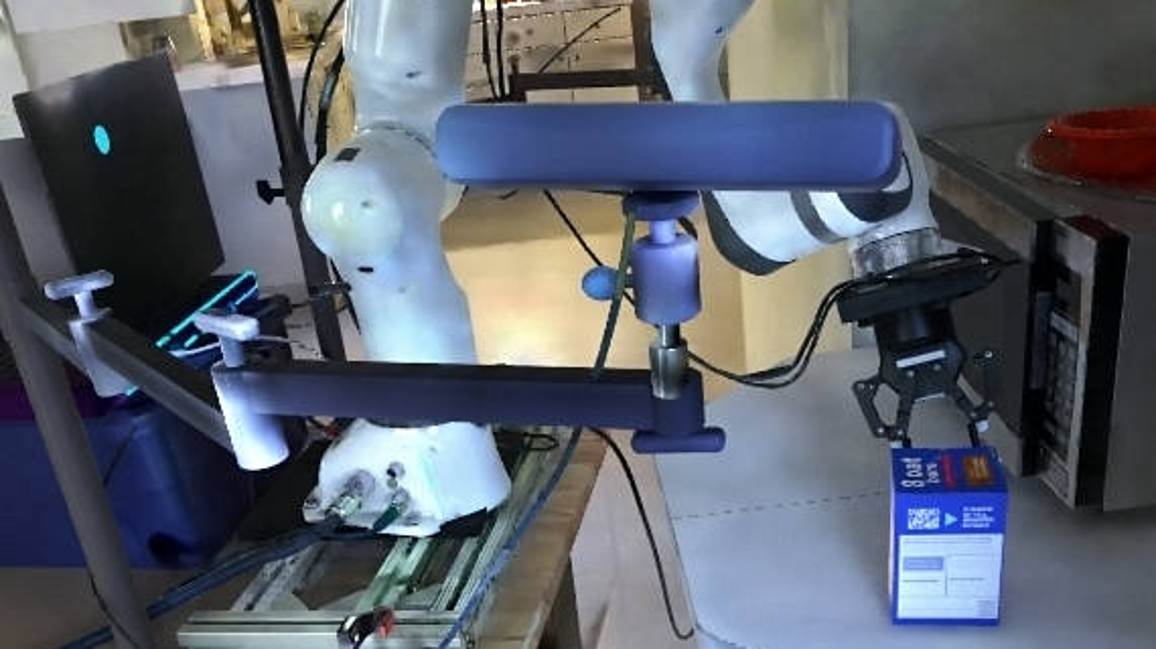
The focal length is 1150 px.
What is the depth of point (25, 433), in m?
1.188
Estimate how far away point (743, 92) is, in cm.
242.0
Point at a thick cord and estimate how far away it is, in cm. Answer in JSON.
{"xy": [256, 560], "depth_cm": 113.0}
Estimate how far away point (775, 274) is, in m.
2.283
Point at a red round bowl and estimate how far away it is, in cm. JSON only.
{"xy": [1096, 147], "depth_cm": 115.9}
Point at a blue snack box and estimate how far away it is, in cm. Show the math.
Pixel: (937, 585)
Opposite edges: (946, 624), (949, 448)
Span in pixels = sqrt((949 - 946)^2 + (624 - 448)^2) = 176 px
Real span: about 16.0 cm
Distance = focal length * real span / span in pixels = 1150 * 16.0 / 176 = 104.5 cm
